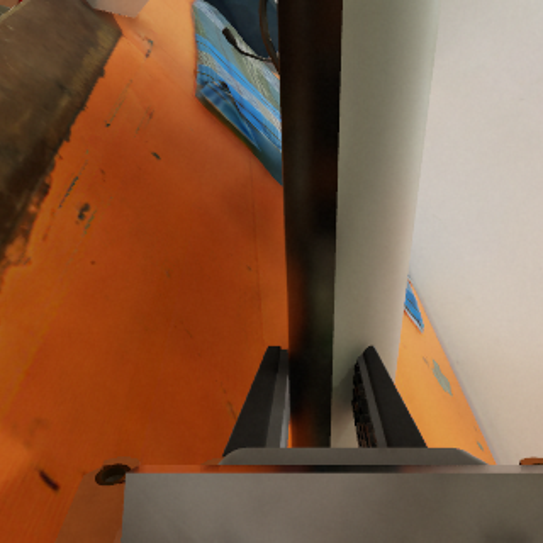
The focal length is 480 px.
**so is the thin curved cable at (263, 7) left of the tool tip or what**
yes

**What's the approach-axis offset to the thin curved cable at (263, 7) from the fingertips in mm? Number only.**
215

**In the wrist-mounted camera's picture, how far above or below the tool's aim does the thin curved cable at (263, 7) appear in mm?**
170 up

